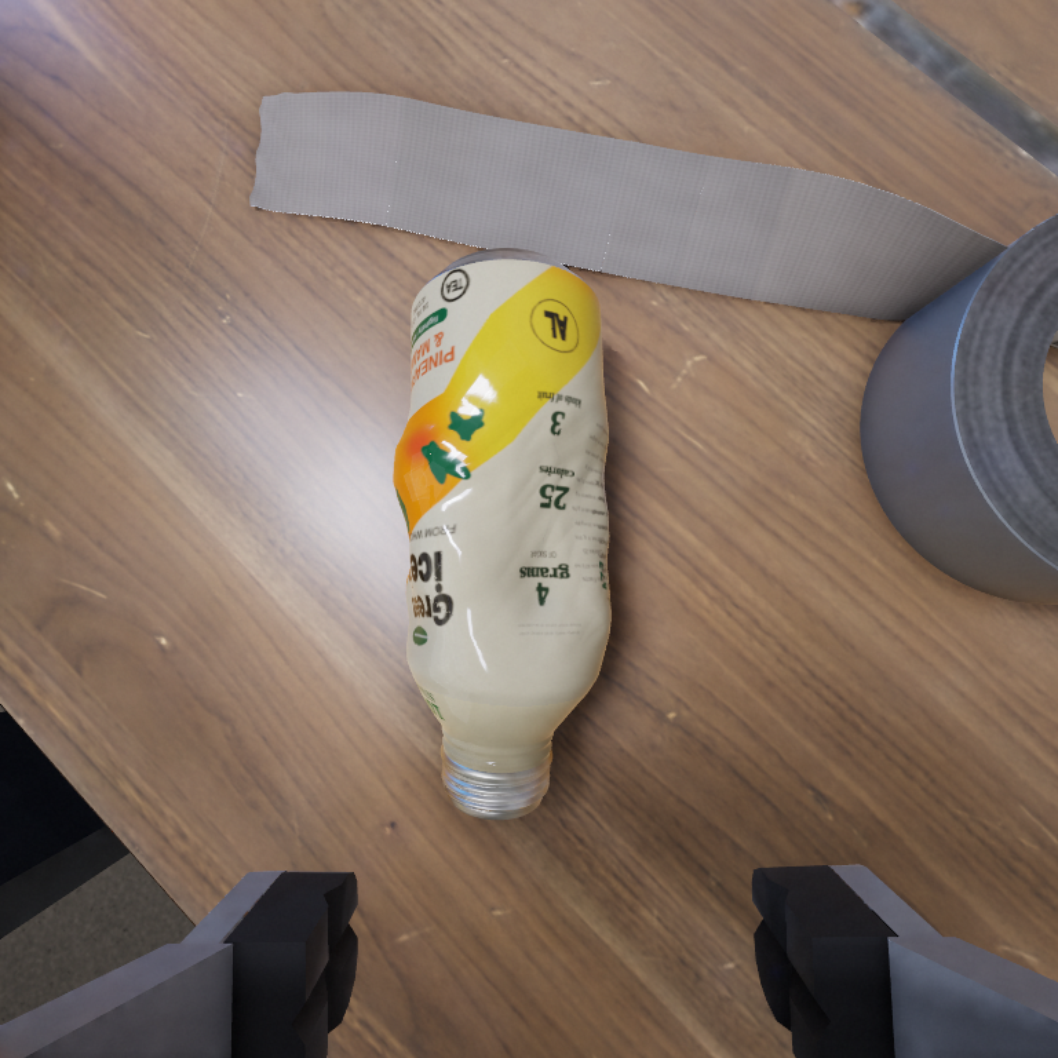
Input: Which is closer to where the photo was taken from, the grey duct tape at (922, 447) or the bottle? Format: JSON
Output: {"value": "bottle"}
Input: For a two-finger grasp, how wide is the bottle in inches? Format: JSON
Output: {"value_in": 2.5}
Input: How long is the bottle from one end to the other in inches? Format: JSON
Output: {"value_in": 6.8}
